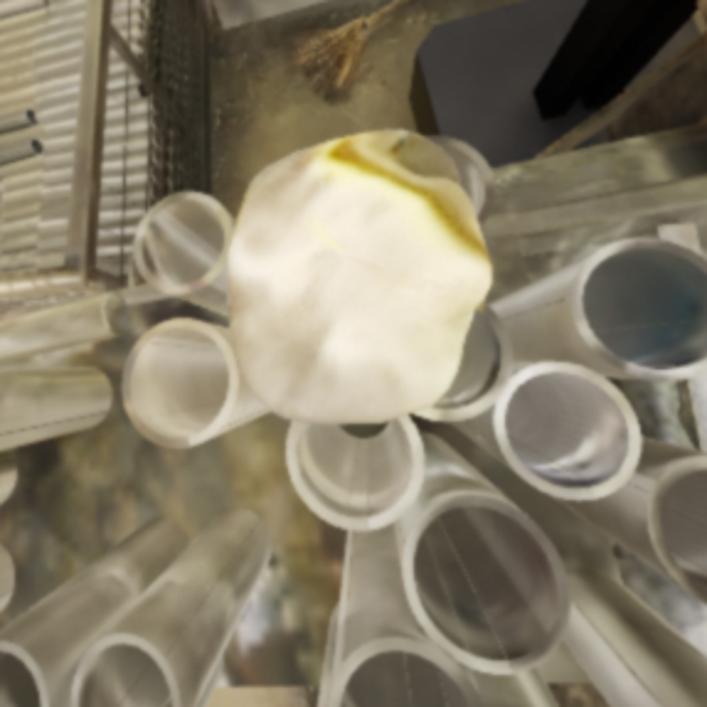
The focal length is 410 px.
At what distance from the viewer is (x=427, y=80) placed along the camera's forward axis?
3.248 feet

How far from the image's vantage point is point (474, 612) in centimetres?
20.3

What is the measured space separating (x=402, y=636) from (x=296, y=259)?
0.445 feet

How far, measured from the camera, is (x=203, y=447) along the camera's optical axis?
33.8 cm

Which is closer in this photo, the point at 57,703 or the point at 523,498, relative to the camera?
the point at 57,703

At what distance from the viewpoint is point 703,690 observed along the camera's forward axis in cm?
23.3

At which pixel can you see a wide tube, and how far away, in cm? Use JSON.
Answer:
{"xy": [617, 296], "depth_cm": 22.3}

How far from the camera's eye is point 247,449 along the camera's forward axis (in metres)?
0.337

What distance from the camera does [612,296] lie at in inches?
8.91

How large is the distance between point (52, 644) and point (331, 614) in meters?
0.186

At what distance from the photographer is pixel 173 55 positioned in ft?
2.952

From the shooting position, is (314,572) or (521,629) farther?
(314,572)

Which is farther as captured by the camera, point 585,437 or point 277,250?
point 585,437

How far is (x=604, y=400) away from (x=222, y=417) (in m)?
0.153

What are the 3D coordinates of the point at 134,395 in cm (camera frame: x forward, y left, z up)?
(17.3, 10.0, -1.6)

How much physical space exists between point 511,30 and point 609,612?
121.4 centimetres

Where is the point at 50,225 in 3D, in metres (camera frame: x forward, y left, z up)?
(0.833, 0.753, 0.314)

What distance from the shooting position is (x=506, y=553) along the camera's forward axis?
8.85 inches
